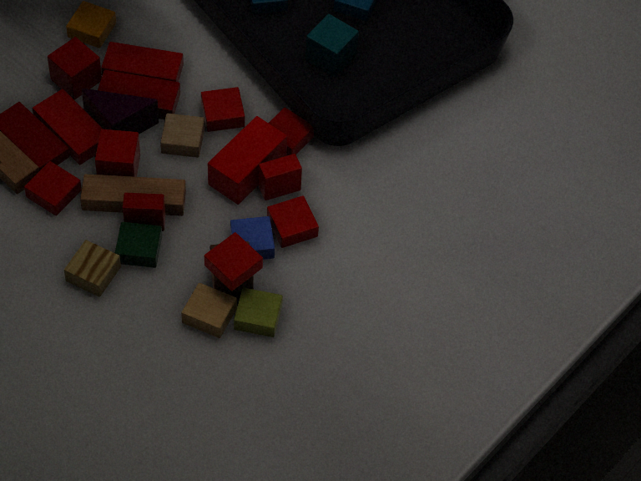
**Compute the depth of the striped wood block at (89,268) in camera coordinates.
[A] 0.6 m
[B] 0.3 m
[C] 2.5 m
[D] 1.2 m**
[D] 1.2 m

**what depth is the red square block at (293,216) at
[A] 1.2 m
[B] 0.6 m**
[A] 1.2 m

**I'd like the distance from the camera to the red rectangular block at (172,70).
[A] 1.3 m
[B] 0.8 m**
[A] 1.3 m

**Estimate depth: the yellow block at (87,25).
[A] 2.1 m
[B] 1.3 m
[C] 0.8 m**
[B] 1.3 m

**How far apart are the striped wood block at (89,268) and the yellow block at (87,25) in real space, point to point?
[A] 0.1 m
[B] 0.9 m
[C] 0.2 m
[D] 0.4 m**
[C] 0.2 m

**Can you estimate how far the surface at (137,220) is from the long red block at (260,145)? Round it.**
0.1 m.

